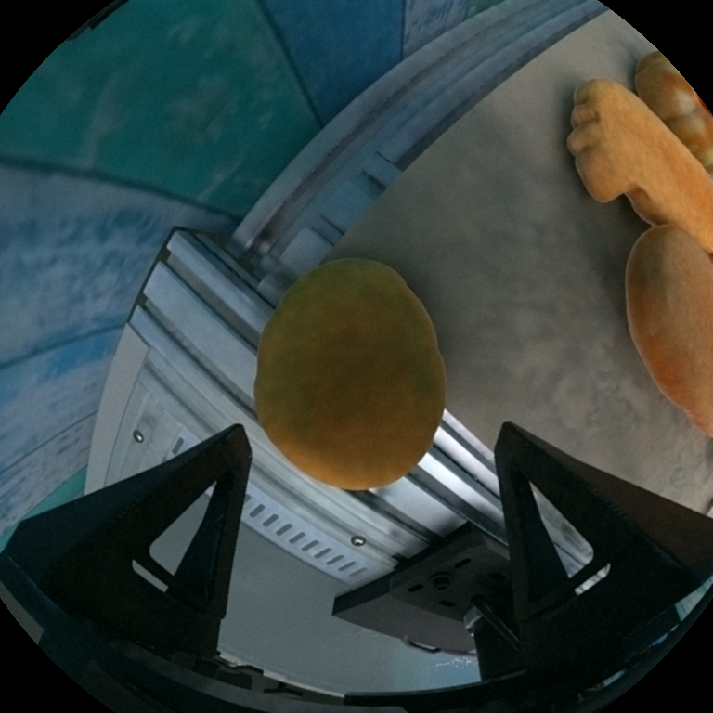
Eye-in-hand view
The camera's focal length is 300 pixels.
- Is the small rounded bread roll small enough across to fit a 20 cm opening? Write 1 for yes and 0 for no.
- 1
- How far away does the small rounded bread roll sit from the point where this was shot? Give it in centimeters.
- 9.1 cm
